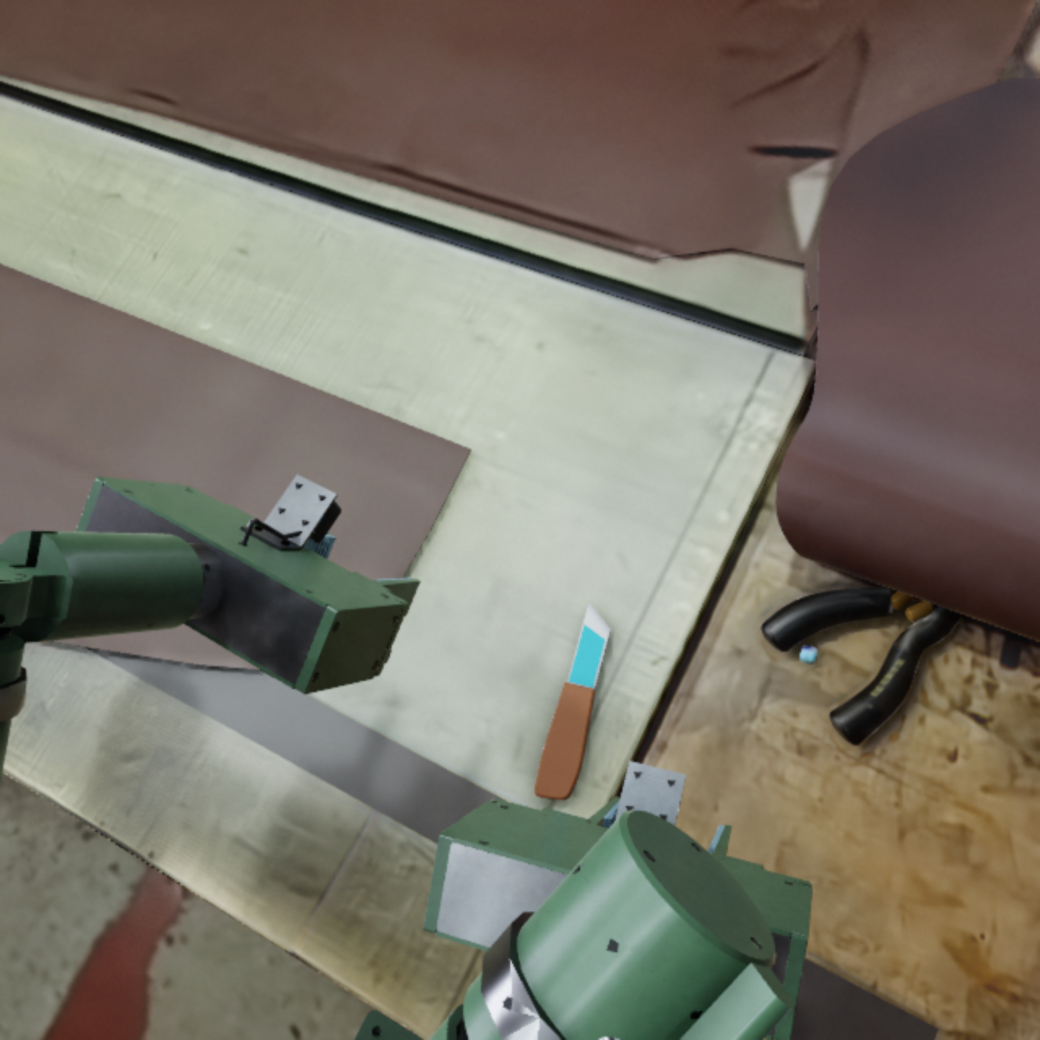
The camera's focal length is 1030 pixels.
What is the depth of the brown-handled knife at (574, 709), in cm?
73.3
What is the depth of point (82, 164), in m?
1.047
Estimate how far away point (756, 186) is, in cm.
87.6
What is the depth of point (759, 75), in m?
0.920
